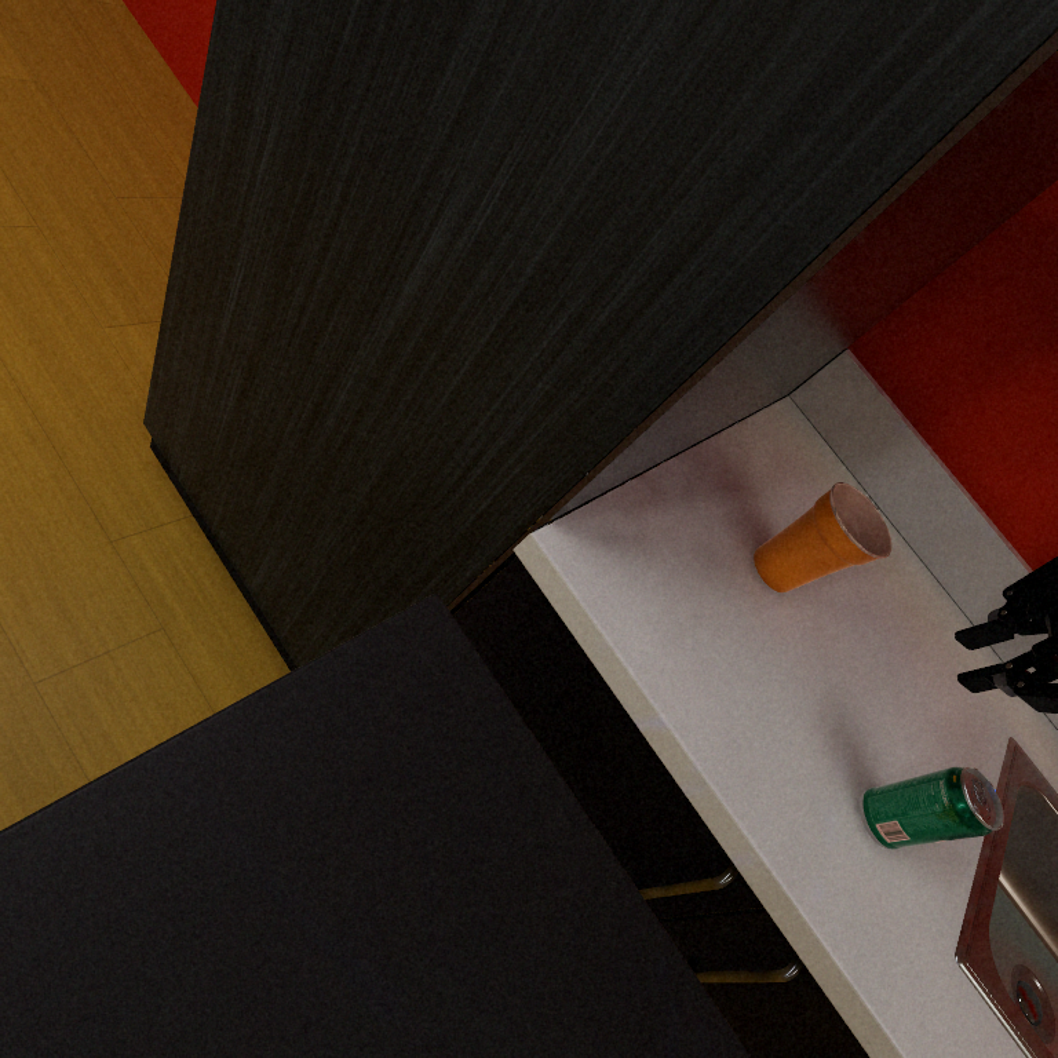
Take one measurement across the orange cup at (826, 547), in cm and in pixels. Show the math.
Real span ≈ 13.2 cm
Opposite edges: (776, 590), (875, 508)
Span in pixels = √((875 - 776)² + (590 - 508)²) = 129 px
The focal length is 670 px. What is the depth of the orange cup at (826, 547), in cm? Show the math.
Distance = focal length × real span / span in pixels = 670 × 13.2 / 129 = 68.6 cm
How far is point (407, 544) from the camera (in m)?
0.753
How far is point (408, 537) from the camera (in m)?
0.747
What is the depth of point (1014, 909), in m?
0.849
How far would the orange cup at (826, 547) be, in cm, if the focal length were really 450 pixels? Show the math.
Distance = focal length × real span / span in pixels = 450 × 13.2 / 129 = 46.0 cm
